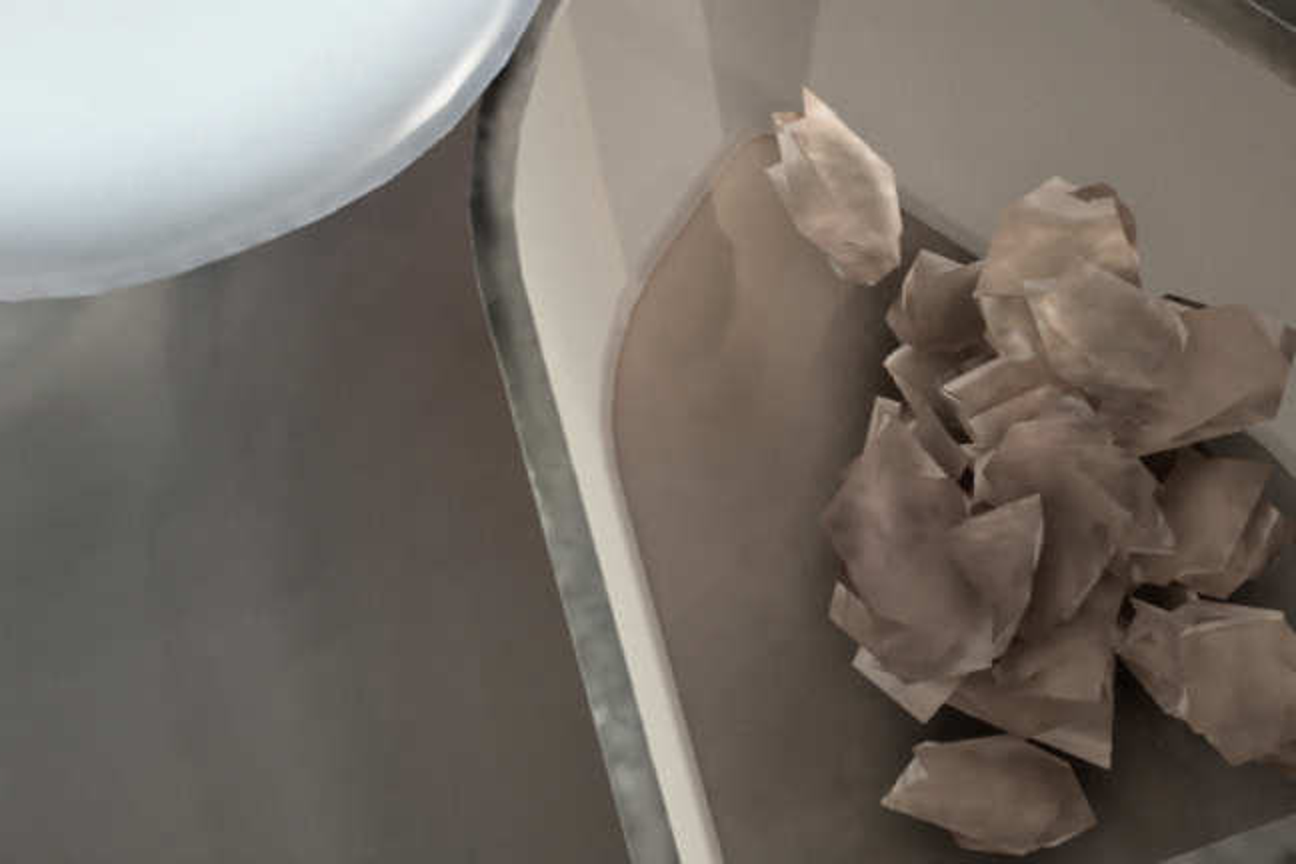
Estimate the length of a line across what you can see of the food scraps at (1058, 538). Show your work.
Actual size ~ 6.9 cm
Edge pixels: (1058, 176), (1058, 843)
Size in the image = 843 - 176 = 667 px
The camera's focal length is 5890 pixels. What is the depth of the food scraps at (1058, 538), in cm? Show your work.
Depth = focal length * actual size / size in the image = 5890 * 6.9 / 667 = 60.9 cm
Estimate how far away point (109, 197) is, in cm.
54.1
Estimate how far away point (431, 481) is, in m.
0.633
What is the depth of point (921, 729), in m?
0.624
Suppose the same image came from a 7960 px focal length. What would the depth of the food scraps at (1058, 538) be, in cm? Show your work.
Depth = focal length * actual size / size in the image = 7960 * 6.9 / 667 = 82.3 cm
